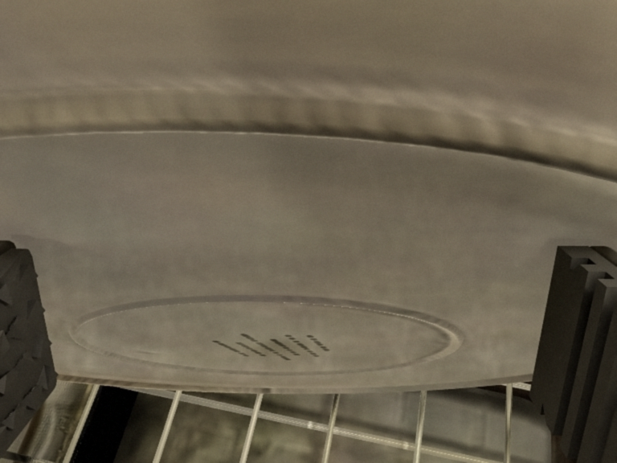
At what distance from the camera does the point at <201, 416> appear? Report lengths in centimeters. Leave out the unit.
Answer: 32.8
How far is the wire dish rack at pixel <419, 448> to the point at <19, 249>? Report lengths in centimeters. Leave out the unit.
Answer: 25.4
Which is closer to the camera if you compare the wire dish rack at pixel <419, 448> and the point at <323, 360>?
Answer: point at <323, 360>
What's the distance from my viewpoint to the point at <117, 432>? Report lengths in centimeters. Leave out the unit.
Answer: 32.0
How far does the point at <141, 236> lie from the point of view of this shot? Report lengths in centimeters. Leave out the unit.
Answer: 7.1
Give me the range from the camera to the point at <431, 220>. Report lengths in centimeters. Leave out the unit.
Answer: 6.5
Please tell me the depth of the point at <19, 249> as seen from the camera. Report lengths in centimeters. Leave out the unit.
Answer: 6.6
